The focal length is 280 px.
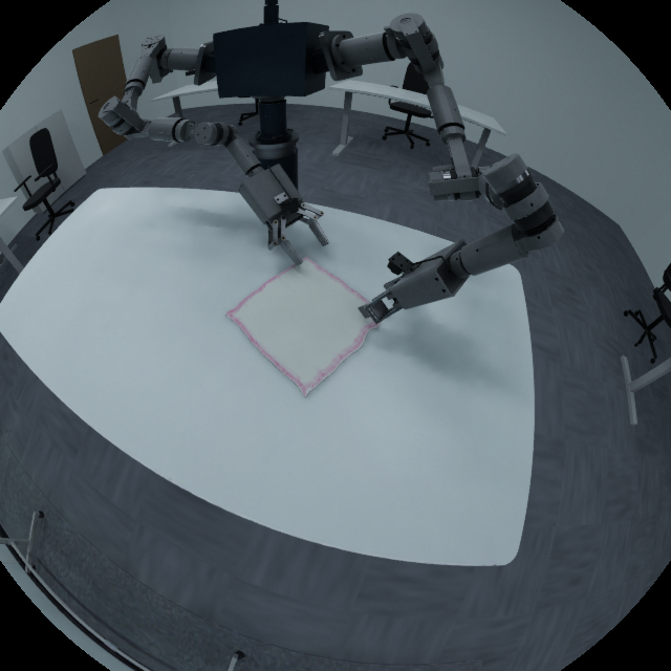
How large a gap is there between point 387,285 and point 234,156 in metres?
0.409

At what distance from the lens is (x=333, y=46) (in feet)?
1.295

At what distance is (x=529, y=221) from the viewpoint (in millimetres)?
205

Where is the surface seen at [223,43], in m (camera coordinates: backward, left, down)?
(-0.393, 0.293, -0.766)

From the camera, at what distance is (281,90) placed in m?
0.516

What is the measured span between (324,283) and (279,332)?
0.142 m

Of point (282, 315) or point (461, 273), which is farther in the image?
point (282, 315)

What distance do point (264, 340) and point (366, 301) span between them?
0.684 ft

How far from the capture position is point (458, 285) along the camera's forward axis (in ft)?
1.070

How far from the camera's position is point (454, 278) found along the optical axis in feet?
1.065

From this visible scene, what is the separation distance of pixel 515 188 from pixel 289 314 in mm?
417

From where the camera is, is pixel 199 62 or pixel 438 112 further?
pixel 199 62

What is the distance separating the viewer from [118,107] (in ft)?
1.039

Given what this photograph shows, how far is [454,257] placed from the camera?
0.319m

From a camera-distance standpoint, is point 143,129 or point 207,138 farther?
point 143,129

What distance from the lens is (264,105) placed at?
1.926ft

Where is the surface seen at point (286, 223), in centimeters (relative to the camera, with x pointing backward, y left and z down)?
(-51.5, 9.7, -22.1)
